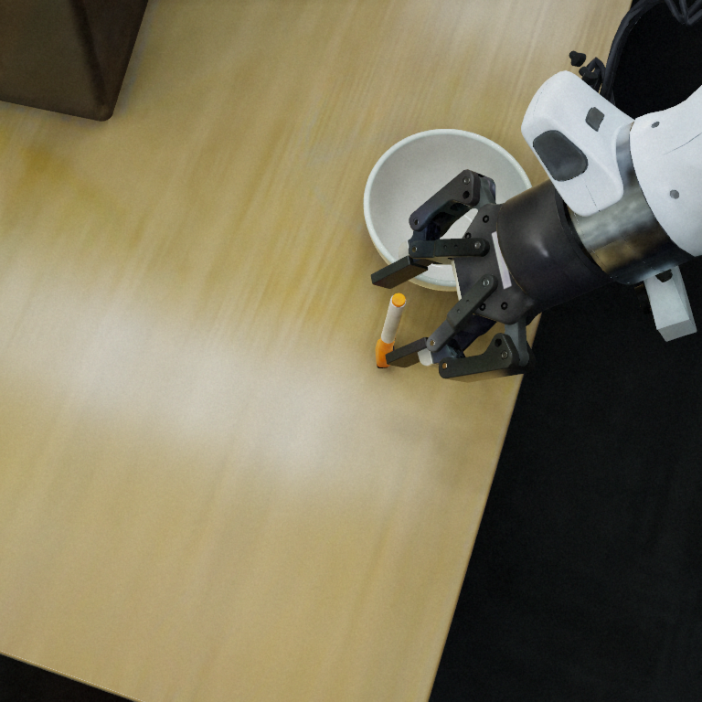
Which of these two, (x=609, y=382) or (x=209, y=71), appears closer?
(x=209, y=71)

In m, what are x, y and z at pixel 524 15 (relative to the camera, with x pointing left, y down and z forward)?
(-0.149, -0.287, 1.001)

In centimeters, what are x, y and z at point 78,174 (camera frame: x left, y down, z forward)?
(21.6, -14.0, 92.2)

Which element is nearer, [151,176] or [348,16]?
[151,176]

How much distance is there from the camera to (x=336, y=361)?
0.886 metres

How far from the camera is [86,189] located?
91.8 centimetres

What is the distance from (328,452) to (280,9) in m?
0.387

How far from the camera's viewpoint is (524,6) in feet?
3.295

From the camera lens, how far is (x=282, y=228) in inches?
36.18

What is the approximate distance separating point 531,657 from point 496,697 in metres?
0.071

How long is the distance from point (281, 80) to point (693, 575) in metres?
0.979

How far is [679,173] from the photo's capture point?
0.636 metres

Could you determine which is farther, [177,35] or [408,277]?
[177,35]

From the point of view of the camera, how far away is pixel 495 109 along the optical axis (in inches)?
38.13

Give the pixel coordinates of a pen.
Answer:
(398, 298)

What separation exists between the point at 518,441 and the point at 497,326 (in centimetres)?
76.3

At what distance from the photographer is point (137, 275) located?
89.7 centimetres

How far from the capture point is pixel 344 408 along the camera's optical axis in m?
0.874
